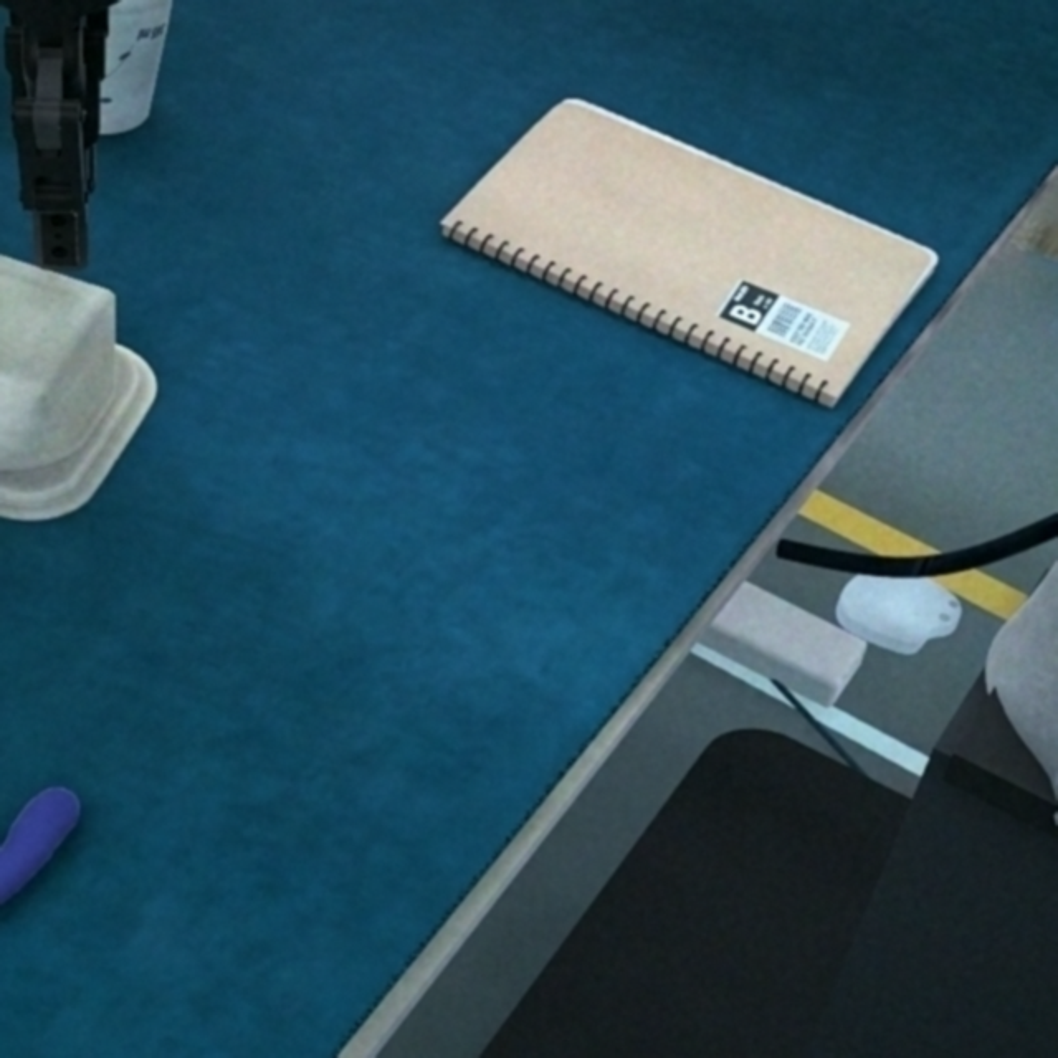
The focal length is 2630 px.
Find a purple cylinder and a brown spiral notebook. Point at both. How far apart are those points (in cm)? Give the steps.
Purple cylinder: pixel (25, 860), depth ≈ 91.6 cm
Brown spiral notebook: pixel (587, 202), depth ≈ 130.0 cm
Difference in the image plane ≈ 34.4 cm
Depth difference = 130.0 - 91.6 = 38.4 cm
Distance = sqrt(difference in the image plane^2 + depth difference^2) = sqrt(34.4^2 + 38.4^2) = 51.6 cm
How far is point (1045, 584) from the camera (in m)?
1.07
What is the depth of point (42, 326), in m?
1.08
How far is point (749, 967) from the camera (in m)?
1.76
